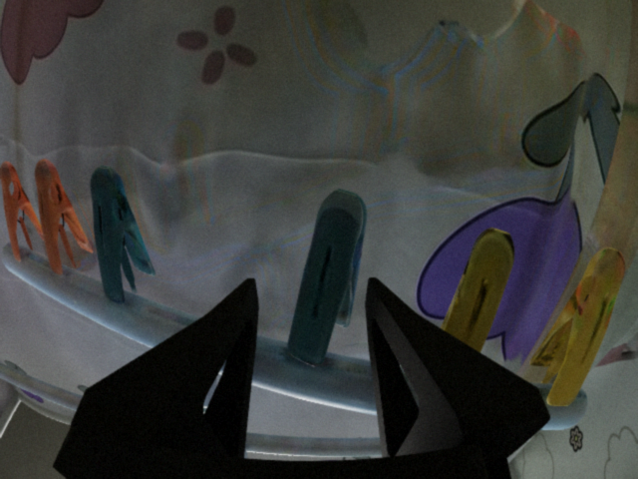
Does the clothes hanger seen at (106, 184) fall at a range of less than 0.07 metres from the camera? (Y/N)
N
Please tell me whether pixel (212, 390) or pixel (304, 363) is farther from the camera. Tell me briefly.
Pixel (212, 390), by depth.
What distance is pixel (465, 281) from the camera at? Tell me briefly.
Looks like 0.097 metres.
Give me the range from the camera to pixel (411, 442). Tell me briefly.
About 0.063 metres.
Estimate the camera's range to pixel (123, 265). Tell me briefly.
0.139 metres.
